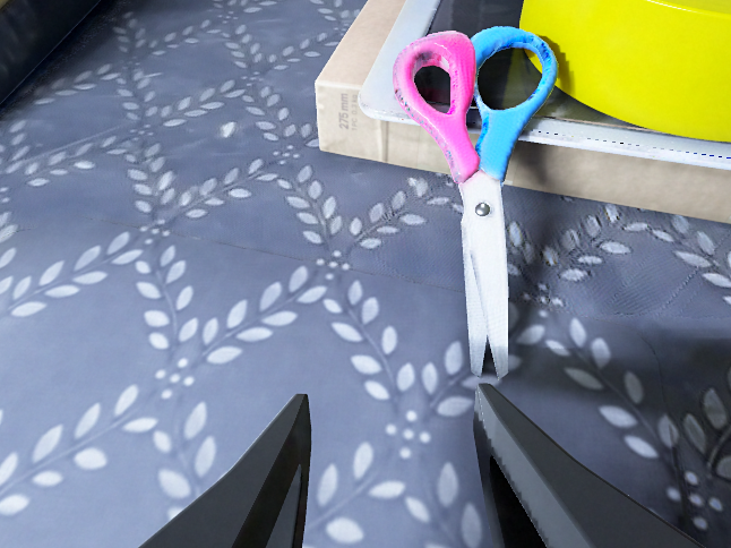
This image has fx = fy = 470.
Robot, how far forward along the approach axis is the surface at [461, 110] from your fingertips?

9.3cm

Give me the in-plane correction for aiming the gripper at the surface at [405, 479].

right by 0.7cm, down by 4.7cm

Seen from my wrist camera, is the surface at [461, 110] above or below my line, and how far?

up by 5.3cm

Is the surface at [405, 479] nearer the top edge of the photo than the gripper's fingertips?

no

